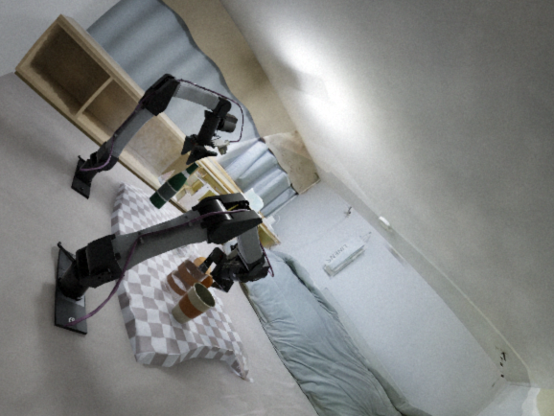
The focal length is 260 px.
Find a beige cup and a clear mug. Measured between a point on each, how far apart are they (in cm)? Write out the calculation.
Beige cup: at (200, 301), depth: about 64.5 cm
Clear mug: at (171, 285), depth: about 70.1 cm
Difference across the image: about 10.7 cm
Depth difference = 70.1 - 64.5 = 5.6 cm
Straight-line distance = sqrt(difference across the image^2 + depth difference^2) = sqrt(10.7^2 + 5.6^2) = 12.1 cm
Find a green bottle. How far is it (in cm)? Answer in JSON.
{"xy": [171, 186], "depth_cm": 106.2}
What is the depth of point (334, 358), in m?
1.386
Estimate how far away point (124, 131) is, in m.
0.709
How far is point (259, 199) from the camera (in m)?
1.948
